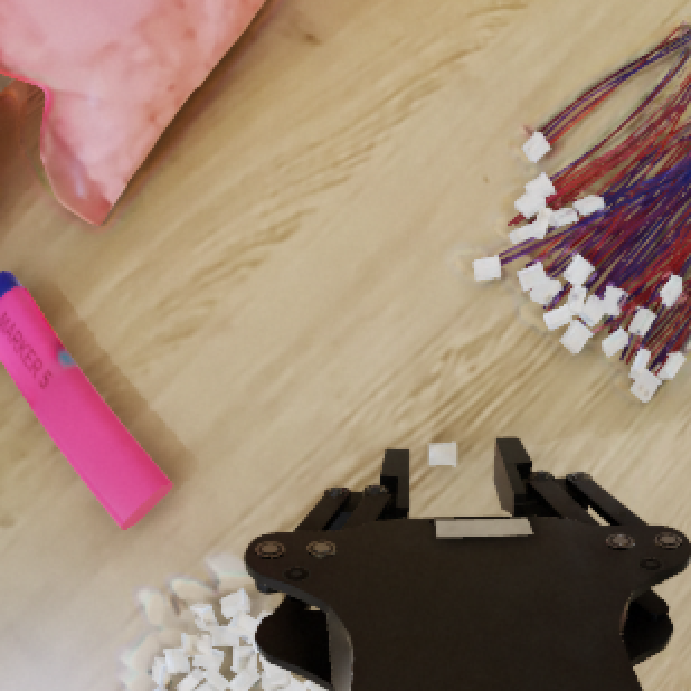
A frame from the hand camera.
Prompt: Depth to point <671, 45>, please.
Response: About 22.0 cm

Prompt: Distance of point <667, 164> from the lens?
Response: About 21.1 cm

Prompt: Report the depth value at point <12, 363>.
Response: About 21.1 cm

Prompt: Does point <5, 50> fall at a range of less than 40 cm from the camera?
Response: Yep

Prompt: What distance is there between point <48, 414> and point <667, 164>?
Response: About 25.8 cm

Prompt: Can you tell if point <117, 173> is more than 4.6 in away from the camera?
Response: Yep

